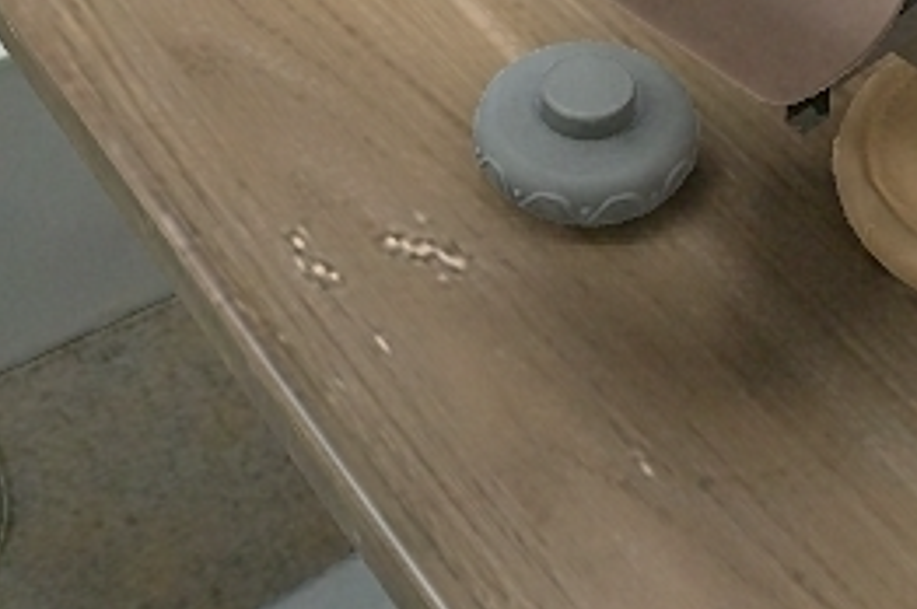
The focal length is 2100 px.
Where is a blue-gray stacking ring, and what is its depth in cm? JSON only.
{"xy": [575, 124], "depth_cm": 53.5}
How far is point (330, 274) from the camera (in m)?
0.532
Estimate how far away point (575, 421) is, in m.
0.500
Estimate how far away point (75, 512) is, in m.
1.520
